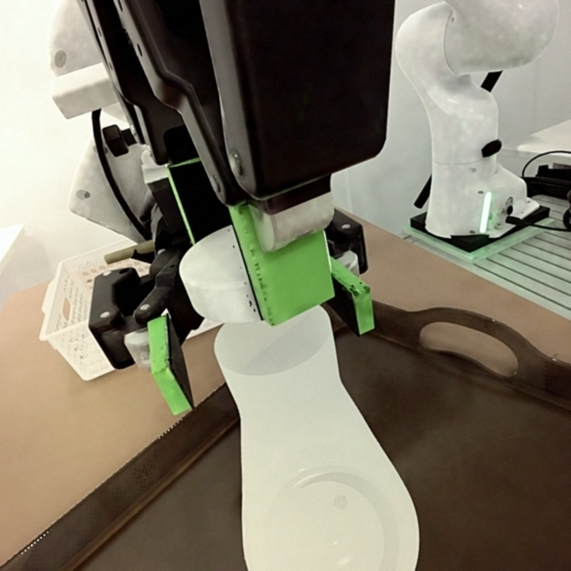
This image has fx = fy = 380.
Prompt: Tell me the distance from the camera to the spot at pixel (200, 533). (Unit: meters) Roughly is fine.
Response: 0.26 metres

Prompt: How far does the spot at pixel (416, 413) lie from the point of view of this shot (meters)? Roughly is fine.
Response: 0.30 metres

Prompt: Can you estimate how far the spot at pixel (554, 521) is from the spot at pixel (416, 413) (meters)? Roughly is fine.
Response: 0.10 metres

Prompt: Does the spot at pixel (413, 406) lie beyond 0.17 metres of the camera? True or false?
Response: true

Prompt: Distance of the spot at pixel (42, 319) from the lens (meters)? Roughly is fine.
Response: 0.57 metres

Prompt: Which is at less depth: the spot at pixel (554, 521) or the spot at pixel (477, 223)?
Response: the spot at pixel (554, 521)

